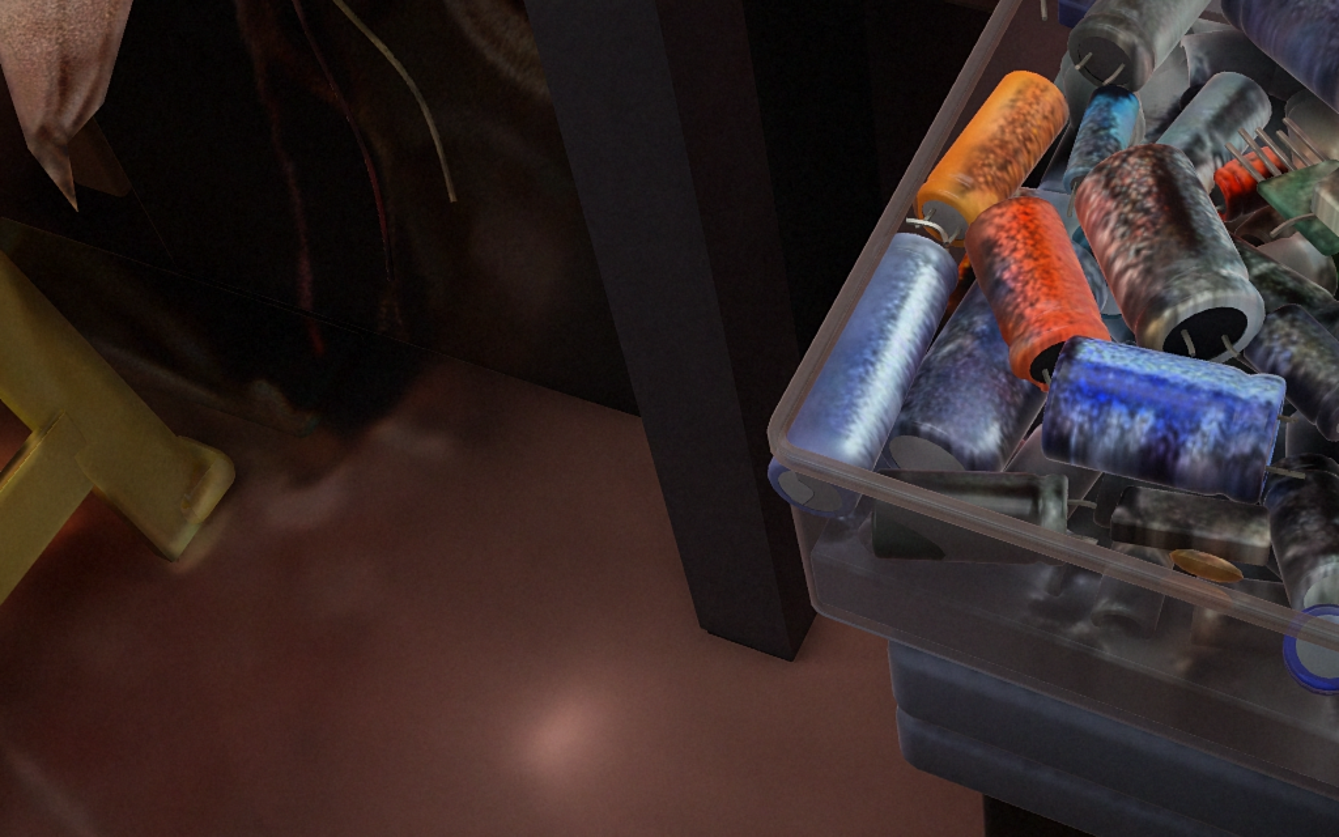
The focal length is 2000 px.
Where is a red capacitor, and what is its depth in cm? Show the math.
Location: (1061, 301)
Edge pixels: (992, 309), (1083, 272)
Size in pixels = sqrt((1083 - 992)^2 + (309 - 272)^2) = 98 px
Real size ≈ 1.3 cm
Depth = focal length * real size / size in pixels = 2000 * 1.3 / 98 = 26.5 cm
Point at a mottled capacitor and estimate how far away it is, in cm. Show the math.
Location: (1165, 241)
Edge pixels: (1110, 288), (1226, 230)
Size in pixels = sqrt((1226 - 1110)^2 + (288 - 230)^2) = 130 px
Real size ≈ 1.6 cm
Depth = focal length * real size / size in pixels = 2000 * 1.6 / 130 = 24.6 cm
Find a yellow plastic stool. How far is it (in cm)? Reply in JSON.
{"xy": [148, 493], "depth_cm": 114.9}
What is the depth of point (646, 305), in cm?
84.2
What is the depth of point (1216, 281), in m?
0.247
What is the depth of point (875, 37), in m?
0.847
